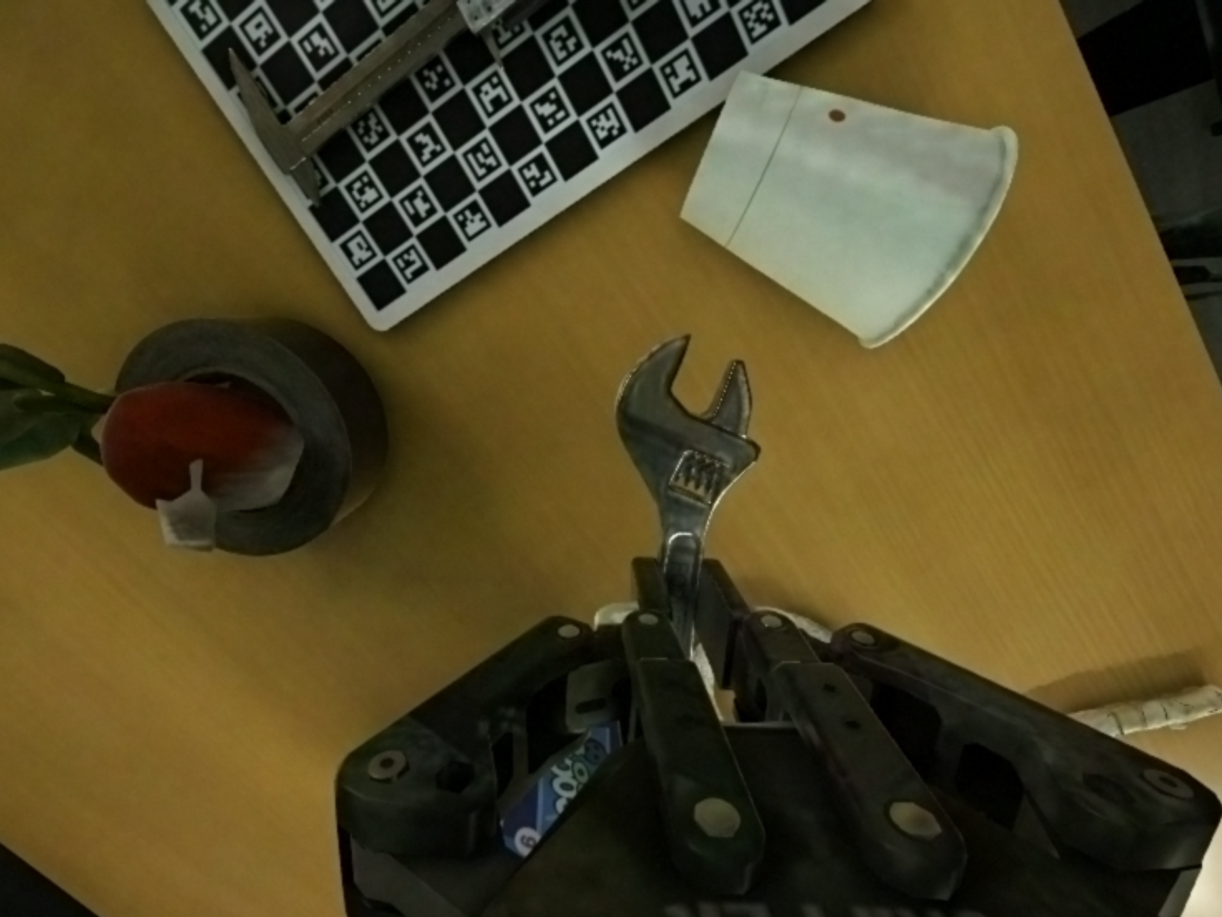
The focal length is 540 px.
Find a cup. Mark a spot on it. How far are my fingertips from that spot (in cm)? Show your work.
Where the fingertips would meet: at (674, 585), depth ≈ 17.0 cm
Cup: at (792, 201), depth ≈ 21.5 cm
Ahead = object depth - fingertip depth = 21.5 - 17.0 = 4.5 cm
Right of the fingertips ≈ 5.4 cm
Down from the fingertips ≈ -14.3 cm
Distance = √(ahead² + right² + down²) = √(4.5² + 5.4² + (-14.3)²) = 15.9 cm
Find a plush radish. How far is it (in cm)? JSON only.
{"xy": [185, 464], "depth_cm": 23.4}
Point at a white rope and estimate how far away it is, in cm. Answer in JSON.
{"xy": [1179, 715], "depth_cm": 33.6}
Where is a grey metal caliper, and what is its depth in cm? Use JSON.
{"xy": [299, 140], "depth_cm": 26.7}
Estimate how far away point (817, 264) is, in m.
0.23
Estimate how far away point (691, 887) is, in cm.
6.5
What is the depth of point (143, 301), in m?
0.31
